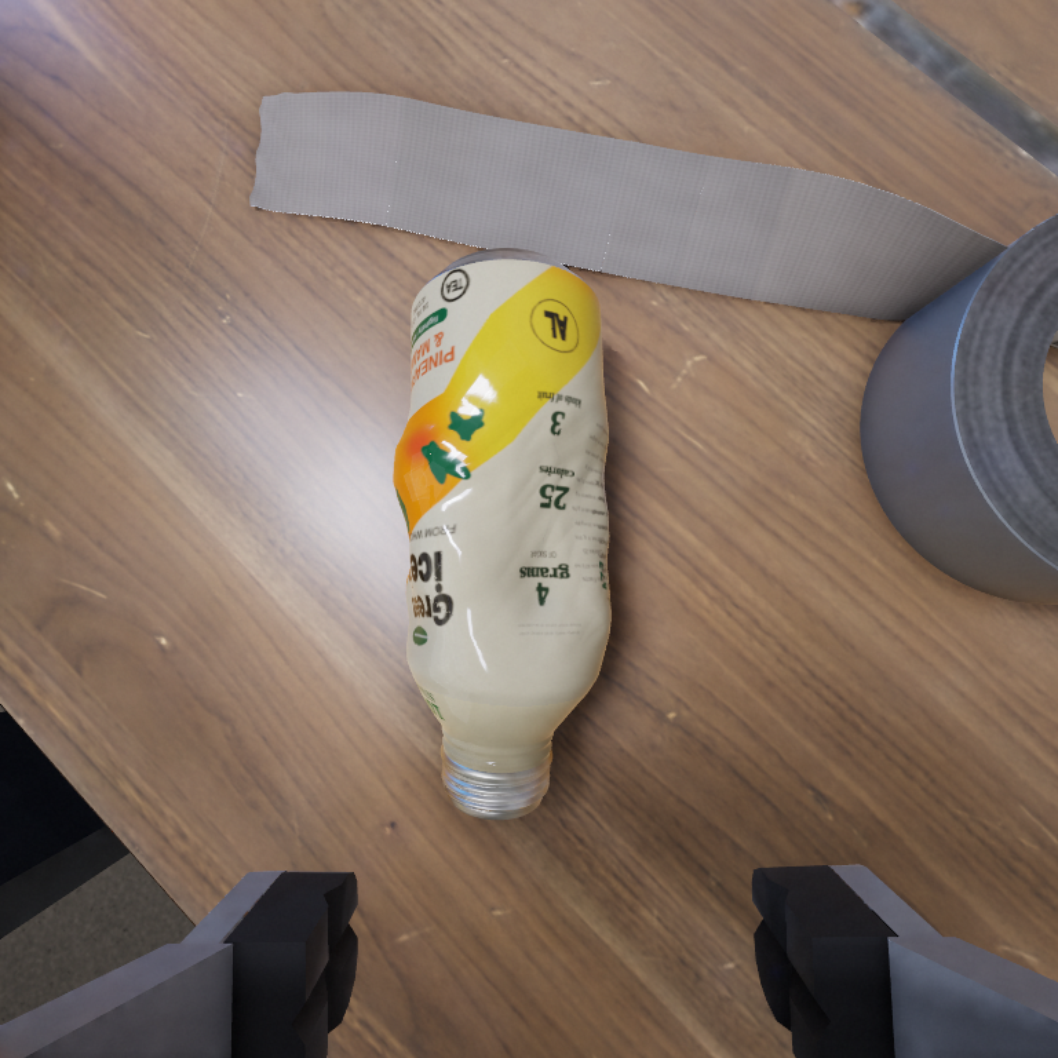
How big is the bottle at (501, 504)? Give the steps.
True size ≈ 17.4 cm
Edge pixels: (497, 248), (506, 819)
Size in the image = √((506 − 497)² + (819 − 248)²) = 571 px
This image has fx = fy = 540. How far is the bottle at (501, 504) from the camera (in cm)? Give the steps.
Distance = focal length × true size / size in the image = 540 × 17.4 / 571 = 16.5 cm
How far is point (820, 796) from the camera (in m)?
0.206
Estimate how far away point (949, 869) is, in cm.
20.2
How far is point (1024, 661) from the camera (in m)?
0.208
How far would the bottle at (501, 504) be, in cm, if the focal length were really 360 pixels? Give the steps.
Distance = focal length × true size / size in the image = 360 × 17.4 / 571 = 11.0 cm
